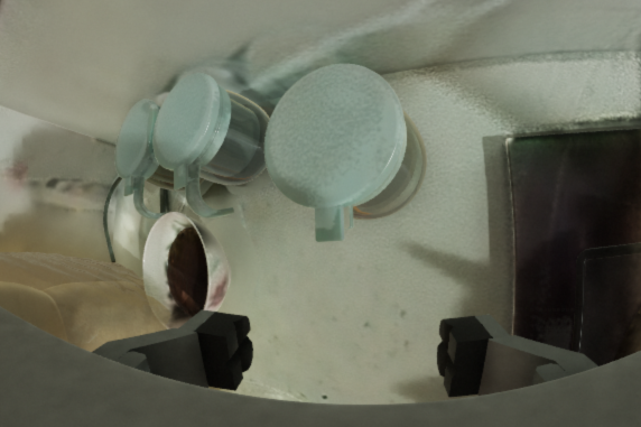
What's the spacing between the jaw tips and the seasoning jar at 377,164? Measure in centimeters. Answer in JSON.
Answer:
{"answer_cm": 9.0}
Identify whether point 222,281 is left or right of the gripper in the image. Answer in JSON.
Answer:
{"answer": "left"}
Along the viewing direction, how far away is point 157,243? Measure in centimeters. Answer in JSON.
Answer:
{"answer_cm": 29.0}
